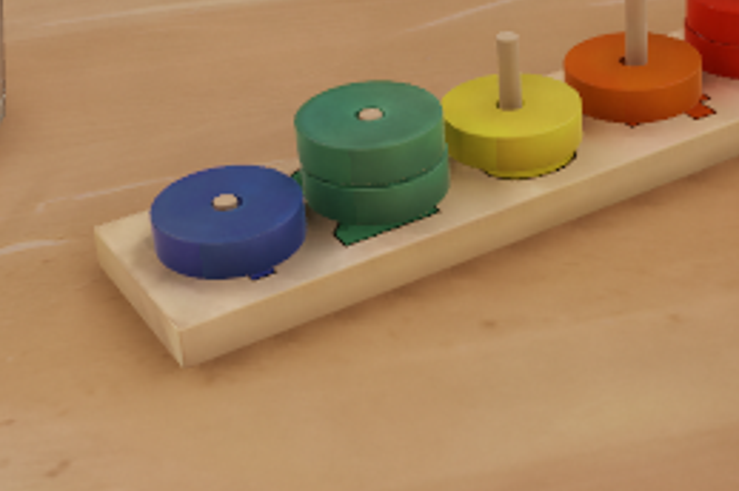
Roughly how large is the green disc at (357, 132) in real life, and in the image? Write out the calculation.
Physical span ≈ 3.7 cm
Edges: (293, 132), (445, 132)
Apparent span = 445 − 293 = 152 px
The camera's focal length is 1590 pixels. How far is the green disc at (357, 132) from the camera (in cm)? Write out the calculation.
Depth = focal length × physical span / apparent span = 1590 × 3.7 / 152 = 38.7 cm
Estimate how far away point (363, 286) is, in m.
0.372
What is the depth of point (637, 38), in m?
0.422
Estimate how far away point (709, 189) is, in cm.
40.6
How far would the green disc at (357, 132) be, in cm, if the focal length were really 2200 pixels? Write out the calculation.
Depth = focal length × physical span / apparent span = 2200 × 3.7 / 152 = 53.6 cm
